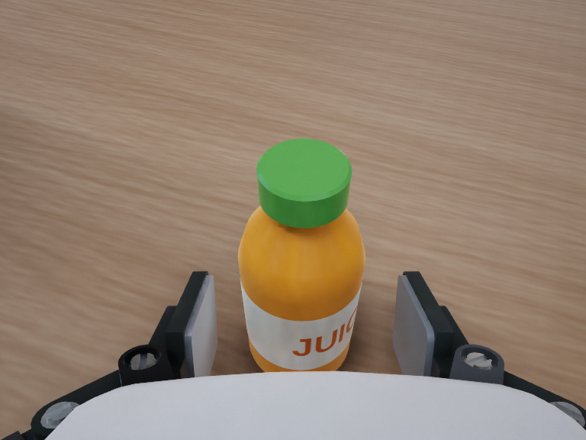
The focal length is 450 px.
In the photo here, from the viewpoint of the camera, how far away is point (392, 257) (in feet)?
0.733

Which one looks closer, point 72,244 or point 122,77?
point 72,244

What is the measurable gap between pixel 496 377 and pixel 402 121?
220mm

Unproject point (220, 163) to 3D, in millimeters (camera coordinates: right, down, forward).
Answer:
(-44, -34, 273)

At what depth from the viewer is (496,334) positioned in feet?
0.640

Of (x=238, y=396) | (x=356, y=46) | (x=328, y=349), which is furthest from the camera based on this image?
(x=356, y=46)

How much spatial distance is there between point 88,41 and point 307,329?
34.6 centimetres

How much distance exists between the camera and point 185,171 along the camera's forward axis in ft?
0.876

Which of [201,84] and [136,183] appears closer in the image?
[136,183]

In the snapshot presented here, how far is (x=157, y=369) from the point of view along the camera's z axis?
0.114 metres

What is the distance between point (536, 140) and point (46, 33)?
395 mm

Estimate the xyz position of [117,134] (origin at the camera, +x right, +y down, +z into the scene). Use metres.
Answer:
(-0.112, -0.055, 0.292)

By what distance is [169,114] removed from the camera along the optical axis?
0.307 meters

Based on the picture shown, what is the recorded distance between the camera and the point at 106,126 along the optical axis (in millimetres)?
298

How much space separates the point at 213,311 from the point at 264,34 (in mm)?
298

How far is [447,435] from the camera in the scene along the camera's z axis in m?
0.075

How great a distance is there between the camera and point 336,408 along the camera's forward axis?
0.081 m
